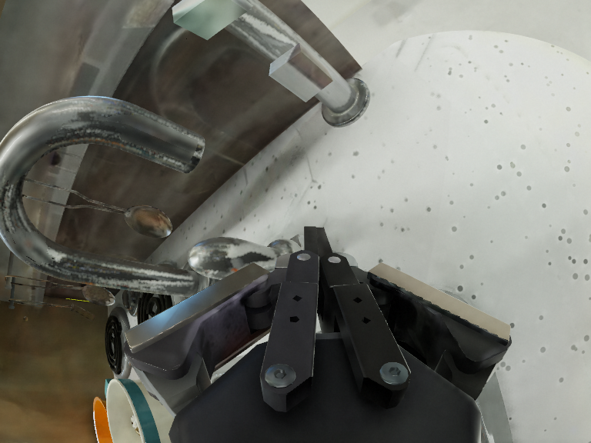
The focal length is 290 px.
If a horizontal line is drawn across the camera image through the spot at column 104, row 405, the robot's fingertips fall above it.
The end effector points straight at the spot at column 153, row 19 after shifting 0.08 m left and 0.13 m up.
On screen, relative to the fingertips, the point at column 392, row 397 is lower.
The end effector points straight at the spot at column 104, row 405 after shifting 0.29 m left and 0.29 m down.
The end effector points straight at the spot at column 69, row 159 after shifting 0.18 m left and 0.05 m up.
